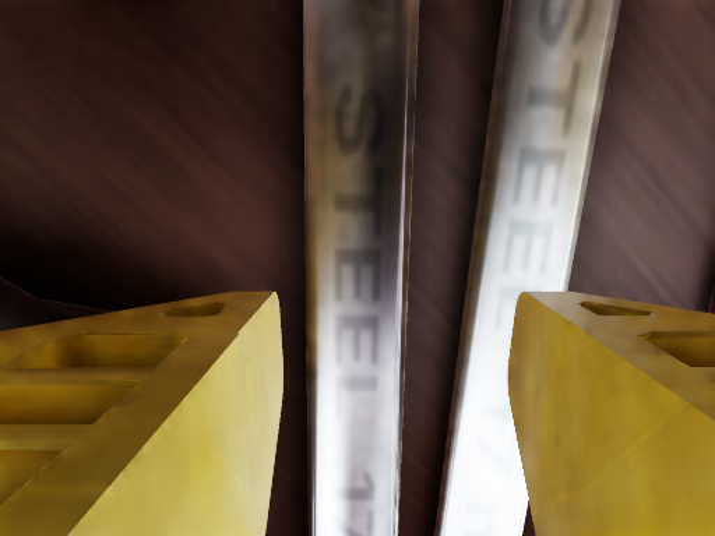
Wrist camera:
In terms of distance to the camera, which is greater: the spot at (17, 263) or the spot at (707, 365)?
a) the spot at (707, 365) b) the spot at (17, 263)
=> b
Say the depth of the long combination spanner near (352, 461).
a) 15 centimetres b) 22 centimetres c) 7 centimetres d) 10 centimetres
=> d
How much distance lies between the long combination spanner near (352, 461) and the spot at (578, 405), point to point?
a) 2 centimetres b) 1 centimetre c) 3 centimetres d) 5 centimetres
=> d
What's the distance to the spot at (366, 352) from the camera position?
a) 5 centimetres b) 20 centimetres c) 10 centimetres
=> c
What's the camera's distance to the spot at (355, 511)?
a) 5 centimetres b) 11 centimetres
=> b
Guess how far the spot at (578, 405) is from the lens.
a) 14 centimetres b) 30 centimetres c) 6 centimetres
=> c
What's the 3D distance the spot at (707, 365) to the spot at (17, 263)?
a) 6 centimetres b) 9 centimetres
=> b
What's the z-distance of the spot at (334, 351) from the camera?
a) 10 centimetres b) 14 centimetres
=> a
